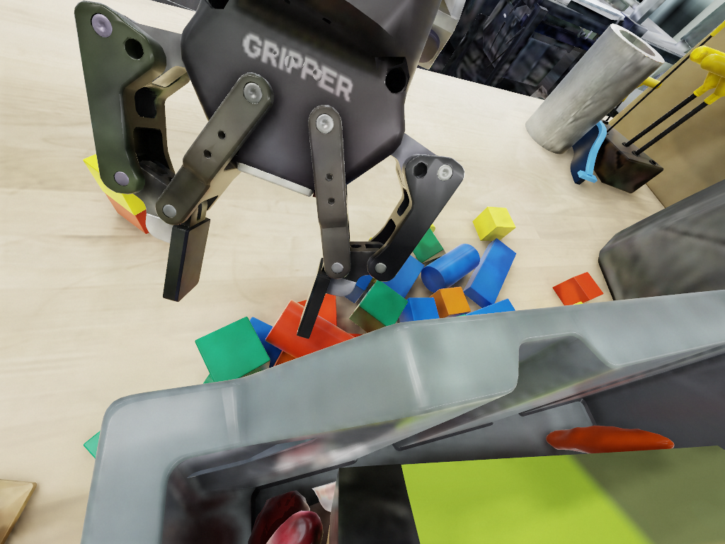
**How far is the gray cylinder located at (x=585, y=93) from where the picture was taken? Give it in centimetres.**
44.3 cm

**distance camera the blue block located at (x=494, y=256)
Give it in centimetres.**
32.2 cm

**Depth-wise, which is further back, point (x=488, y=133) or the red block located at (x=583, y=292)?**
point (x=488, y=133)

**Find the depth of the yellow block located at (x=500, y=220). Give it in centimetres.**
33.2 cm

**whether point (x=708, y=411) is farther from the viewer than point (x=495, y=221)
Answer yes or no.**
no

**Is point (x=697, y=158) or is point (x=19, y=263) the farther one from the camera?**
point (x=697, y=158)

**What's the length of the vector from the blue block located at (x=494, y=256) to the gray cylinder located at (x=585, y=93)? Give it in centimetres.**
34.4 cm

